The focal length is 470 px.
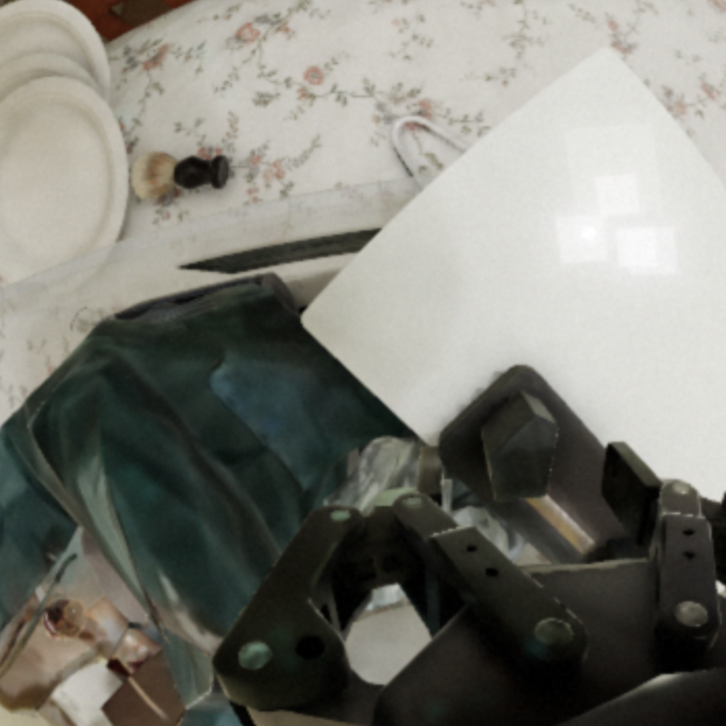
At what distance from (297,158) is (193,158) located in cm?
10.8

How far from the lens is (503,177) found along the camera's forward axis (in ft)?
0.636

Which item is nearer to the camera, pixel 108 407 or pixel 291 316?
pixel 108 407

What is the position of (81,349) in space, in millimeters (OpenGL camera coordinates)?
(-180, 15, -268)

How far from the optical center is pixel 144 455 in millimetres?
196

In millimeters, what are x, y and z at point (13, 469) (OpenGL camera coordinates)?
(-249, -60, -266)

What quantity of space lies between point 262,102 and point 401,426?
1.213 ft

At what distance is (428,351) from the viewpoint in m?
0.215

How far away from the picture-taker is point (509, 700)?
0.178 feet

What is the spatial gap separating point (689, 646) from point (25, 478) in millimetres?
355

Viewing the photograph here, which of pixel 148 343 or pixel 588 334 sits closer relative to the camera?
pixel 588 334

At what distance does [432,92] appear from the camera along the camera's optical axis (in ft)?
1.427

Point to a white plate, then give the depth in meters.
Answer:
[100, 69], 0.408 meters

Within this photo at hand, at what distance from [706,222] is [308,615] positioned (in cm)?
23.3

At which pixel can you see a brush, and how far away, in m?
(173, 175), 0.447 m

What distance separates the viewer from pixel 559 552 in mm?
210

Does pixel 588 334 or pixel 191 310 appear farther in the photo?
pixel 191 310

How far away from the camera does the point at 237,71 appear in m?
0.447

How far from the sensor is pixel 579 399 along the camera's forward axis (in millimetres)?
207
